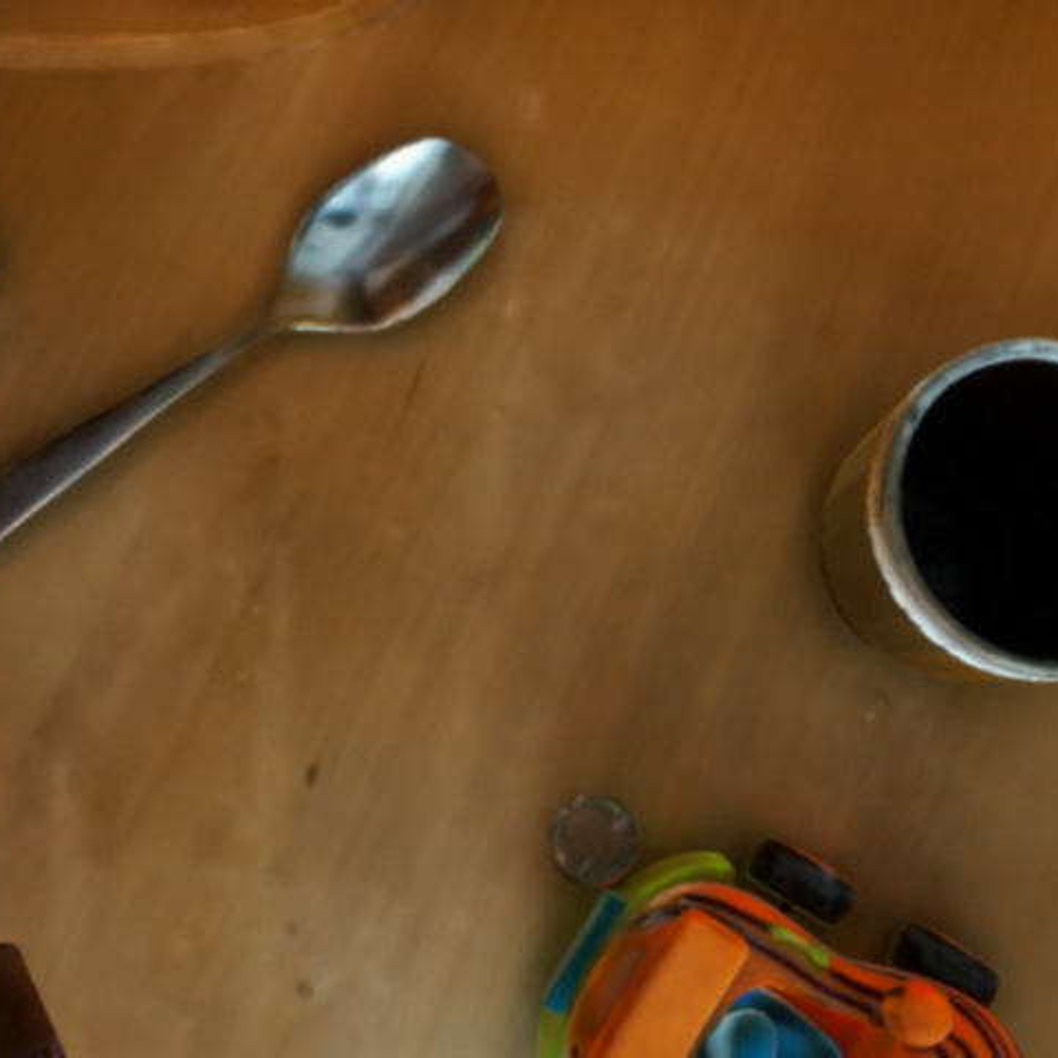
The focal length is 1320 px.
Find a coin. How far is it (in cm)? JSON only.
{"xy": [609, 840], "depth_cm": 34.4}
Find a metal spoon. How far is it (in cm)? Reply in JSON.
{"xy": [366, 254], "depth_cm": 35.9}
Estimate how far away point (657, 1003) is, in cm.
28.0
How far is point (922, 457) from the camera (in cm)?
35.8
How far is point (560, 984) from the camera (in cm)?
31.4
